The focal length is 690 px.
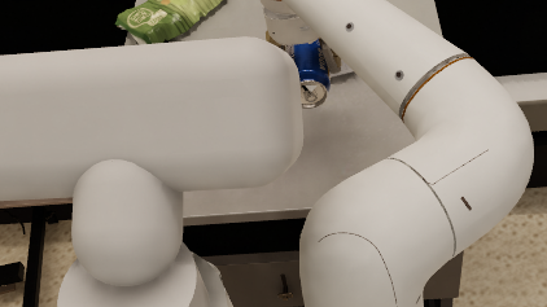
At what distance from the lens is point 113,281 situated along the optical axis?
0.44 m

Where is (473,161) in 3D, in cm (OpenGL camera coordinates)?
(16.5, -0.6, -56.5)

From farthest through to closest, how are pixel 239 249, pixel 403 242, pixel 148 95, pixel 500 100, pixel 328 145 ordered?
pixel 239 249, pixel 328 145, pixel 500 100, pixel 403 242, pixel 148 95

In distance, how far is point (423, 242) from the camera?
0.54 metres

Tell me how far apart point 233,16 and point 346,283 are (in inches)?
34.22

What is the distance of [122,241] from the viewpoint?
42.7 centimetres

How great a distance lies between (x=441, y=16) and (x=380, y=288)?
3.834ft

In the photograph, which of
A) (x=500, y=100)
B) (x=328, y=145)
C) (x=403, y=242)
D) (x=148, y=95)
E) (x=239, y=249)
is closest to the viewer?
(x=148, y=95)

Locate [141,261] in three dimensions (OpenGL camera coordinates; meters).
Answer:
(-0.081, -0.066, -0.433)

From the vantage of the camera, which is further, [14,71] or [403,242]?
[403,242]

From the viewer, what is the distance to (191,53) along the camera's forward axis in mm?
434

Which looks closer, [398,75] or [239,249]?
[398,75]

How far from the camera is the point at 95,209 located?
0.43 meters

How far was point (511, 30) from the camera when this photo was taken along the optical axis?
161.0 cm

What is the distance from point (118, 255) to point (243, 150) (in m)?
0.10

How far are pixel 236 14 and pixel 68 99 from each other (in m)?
0.91

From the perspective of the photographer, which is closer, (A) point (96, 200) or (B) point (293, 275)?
(A) point (96, 200)

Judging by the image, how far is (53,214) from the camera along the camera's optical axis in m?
2.15

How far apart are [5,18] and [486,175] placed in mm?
1366

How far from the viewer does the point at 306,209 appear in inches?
39.33

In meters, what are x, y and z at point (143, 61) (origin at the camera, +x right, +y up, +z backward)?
(-0.083, 0.058, -0.436)

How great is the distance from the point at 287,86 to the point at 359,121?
2.186 ft

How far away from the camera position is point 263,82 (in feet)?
1.40
